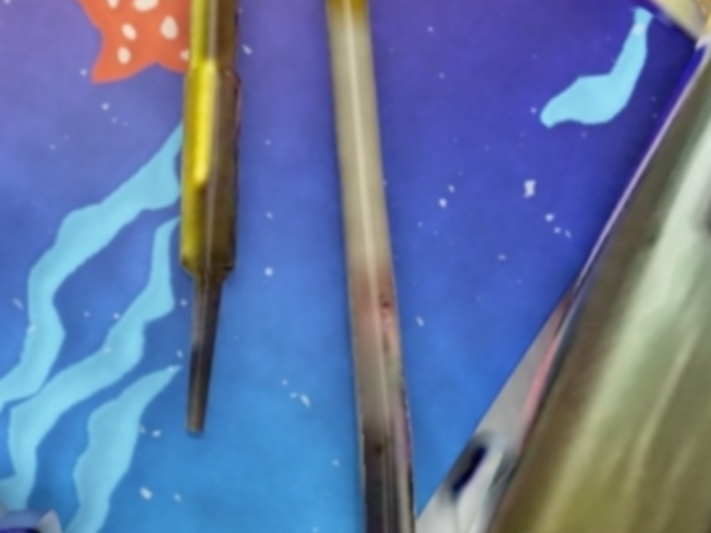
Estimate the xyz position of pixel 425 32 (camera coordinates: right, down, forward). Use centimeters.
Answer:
(0.8, -2.7, 15.1)

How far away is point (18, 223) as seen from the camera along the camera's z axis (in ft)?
0.480

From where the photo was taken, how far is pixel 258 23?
0.490 ft

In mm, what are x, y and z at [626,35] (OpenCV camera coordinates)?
(32, -27, 153)

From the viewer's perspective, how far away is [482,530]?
0.143 m

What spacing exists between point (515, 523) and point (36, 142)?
66 mm

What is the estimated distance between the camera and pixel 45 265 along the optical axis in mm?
146

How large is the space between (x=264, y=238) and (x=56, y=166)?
0.023 m

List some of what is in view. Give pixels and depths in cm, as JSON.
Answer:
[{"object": "green vape pen", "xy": [651, 339], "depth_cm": 13.8}]

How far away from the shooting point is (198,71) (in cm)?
14.5

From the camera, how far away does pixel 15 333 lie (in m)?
0.146

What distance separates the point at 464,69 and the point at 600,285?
1.19 inches

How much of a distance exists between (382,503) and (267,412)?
0.017 meters

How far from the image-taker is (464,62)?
0.151 meters

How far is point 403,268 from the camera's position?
0.149m
